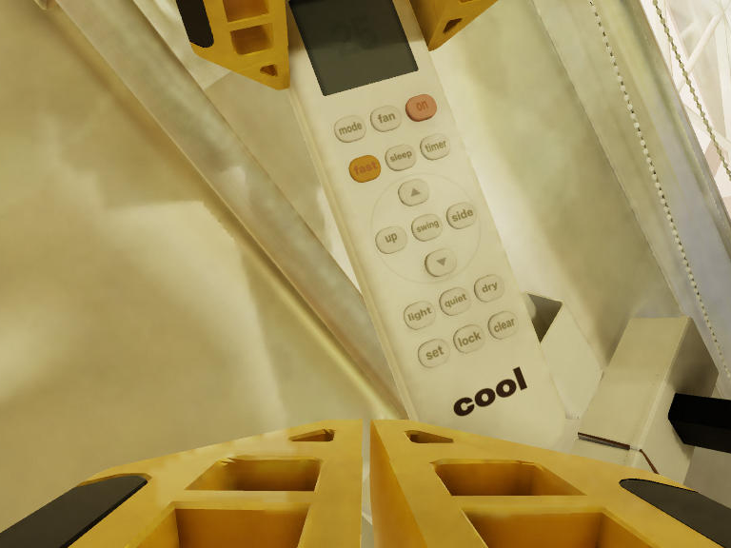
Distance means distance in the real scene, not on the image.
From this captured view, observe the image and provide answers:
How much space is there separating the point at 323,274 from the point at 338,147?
0.247 feet

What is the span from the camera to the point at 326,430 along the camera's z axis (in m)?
0.064

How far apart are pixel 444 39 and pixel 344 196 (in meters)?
0.065

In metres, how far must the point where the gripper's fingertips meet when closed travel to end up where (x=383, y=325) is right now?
0.073

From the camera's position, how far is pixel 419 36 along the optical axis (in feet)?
0.513

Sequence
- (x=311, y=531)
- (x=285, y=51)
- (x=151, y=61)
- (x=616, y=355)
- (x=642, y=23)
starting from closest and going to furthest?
(x=311, y=531), (x=285, y=51), (x=151, y=61), (x=616, y=355), (x=642, y=23)

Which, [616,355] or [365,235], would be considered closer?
[365,235]

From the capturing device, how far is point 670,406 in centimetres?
35.2

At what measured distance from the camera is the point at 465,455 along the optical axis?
53 millimetres

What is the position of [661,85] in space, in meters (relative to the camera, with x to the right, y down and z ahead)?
(0.276, -0.176, 0.466)

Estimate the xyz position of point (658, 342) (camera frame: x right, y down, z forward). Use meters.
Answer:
(0.223, 0.053, 0.381)

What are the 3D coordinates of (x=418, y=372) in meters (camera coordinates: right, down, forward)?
(0.015, 0.029, 0.144)

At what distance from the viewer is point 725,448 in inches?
13.25

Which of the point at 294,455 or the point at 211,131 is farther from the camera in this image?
the point at 211,131

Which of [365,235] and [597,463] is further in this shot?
[365,235]

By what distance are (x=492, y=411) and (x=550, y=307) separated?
202 mm

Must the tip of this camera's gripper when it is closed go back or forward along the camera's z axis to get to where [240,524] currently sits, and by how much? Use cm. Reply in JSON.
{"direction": "back", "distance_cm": 3.5}

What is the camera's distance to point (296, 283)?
0.695ft

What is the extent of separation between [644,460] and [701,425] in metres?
0.046

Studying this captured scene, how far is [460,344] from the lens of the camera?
146mm

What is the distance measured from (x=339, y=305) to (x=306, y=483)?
6.43 inches

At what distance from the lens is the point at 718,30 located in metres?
0.653

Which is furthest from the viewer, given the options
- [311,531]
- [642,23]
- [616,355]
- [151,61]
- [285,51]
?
[642,23]

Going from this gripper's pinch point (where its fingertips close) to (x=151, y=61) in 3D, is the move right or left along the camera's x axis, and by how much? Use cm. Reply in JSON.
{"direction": "left", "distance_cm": 7.7}

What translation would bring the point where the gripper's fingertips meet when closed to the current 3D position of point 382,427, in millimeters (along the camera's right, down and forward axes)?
(3, -7, -9)

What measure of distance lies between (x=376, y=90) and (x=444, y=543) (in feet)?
0.459

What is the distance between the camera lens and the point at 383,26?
0.154 metres
